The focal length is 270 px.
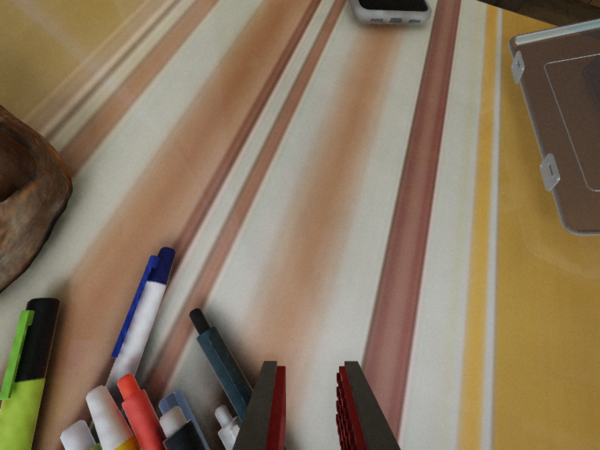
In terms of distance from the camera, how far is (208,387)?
0.125 meters

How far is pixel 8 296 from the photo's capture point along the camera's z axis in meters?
0.130

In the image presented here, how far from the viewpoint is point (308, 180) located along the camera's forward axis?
0.174 metres

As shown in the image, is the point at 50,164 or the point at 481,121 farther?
the point at 481,121

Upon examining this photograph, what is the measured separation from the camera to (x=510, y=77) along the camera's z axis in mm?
237

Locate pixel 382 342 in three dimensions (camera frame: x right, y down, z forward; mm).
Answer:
(42, 60, 140)

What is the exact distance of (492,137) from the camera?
20.6 centimetres

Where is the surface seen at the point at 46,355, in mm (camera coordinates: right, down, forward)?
(-109, 56, 117)

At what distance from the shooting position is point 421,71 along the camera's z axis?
228mm

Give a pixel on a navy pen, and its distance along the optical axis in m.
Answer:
(187, 434), 0.101 m

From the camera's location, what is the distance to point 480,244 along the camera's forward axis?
0.169 metres

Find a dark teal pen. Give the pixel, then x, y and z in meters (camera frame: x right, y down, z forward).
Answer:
(238, 393), at (-0.026, 0.071, 0.116)

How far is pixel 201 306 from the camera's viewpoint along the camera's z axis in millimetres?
138

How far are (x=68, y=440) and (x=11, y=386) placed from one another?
0.109ft

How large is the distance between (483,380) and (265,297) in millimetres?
118

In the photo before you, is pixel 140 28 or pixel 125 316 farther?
pixel 140 28

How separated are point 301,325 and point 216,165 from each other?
4.24 inches

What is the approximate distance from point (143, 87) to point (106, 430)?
19.5 cm

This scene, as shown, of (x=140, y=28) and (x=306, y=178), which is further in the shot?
(x=140, y=28)
